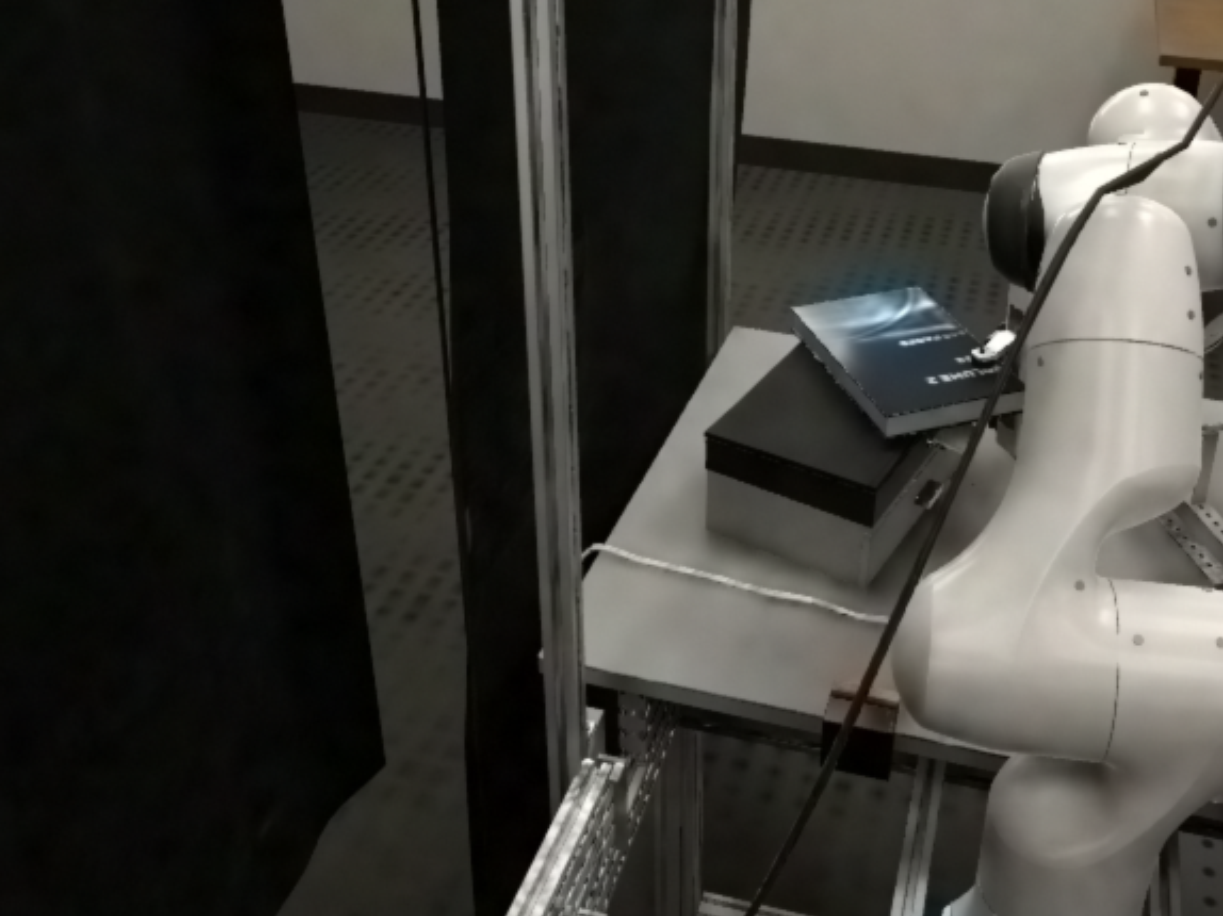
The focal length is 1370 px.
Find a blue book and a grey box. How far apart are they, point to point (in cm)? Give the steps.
Blue book: at (904, 365), depth ≈ 132.9 cm
Grey box: at (817, 486), depth ≈ 124.0 cm
Offset in the image plane ≈ 13.8 cm
Depth offset = 132.9 - 124.0 = 8.9 cm
Total distance = √(offset in the image plane² + depth offset²) = √(13.8² + 8.9²) = 16.4 cm
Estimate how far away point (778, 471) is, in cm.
125.6
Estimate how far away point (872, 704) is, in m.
1.115
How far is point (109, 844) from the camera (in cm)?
103.5
